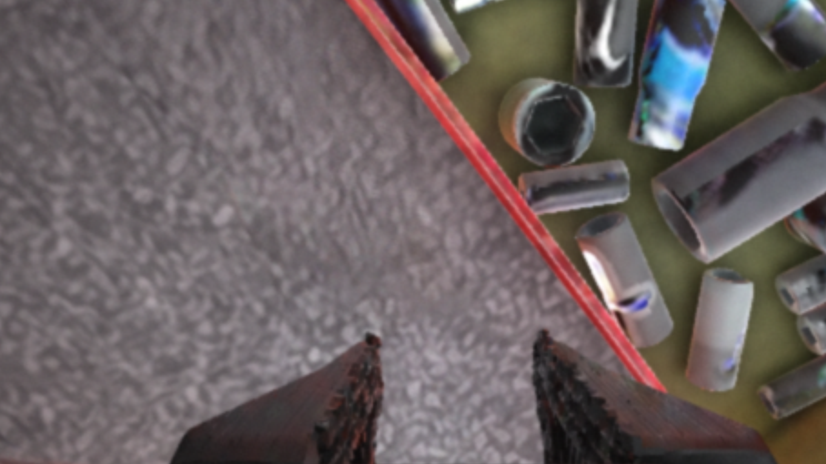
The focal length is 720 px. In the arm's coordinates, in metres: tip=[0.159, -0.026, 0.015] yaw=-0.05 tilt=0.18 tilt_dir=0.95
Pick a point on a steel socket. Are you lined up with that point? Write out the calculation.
Steel socket: pixel (581, 184)
Spot straight below the gripper: (428, 255)
Offset right in the image ≈ 0.051 m
Offset up in the image ≈ 0.030 m
Image right, in the arm's axes = (cos(yaw), sin(yaw)) = (cos(-0.05), sin(-0.05)) = (0.999, -0.050)
Image up, in the arm's axes = (-sin(yaw), cos(yaw)) = (0.050, 0.999)
Move = offset right × image right + offset up × image up = 0.051 × (0.999, -0.050) + 0.030 × (0.050, 0.999) = (0.052, 0.027) m
Target = tip + move = (0.159, -0.026) + (0.052, 0.027) = (0.211, 0.001) m
Distance to move = √(0.052² + 0.027²) = 0.059 m
Lined up (within 0.02 m)? 0.059 ≥ 0.02, so no
